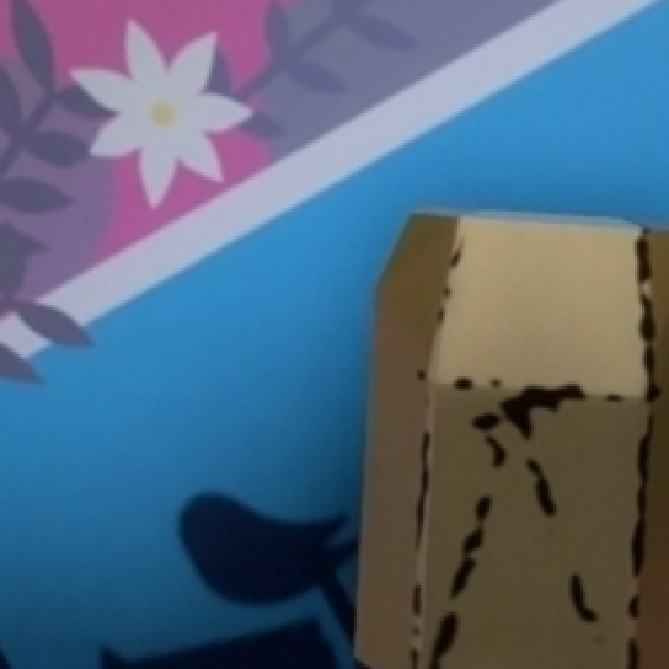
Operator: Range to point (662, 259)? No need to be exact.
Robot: Estimated at 9 cm.
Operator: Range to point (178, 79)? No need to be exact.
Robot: Looks like 11 cm.
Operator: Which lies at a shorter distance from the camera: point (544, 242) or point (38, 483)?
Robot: Point (544, 242) is the nearer one.
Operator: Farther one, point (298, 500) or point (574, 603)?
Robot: Point (298, 500) is more distant.
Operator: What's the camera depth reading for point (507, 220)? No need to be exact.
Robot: Estimated at 9 cm.
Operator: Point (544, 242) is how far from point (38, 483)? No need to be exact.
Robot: Estimated: 4 cm.
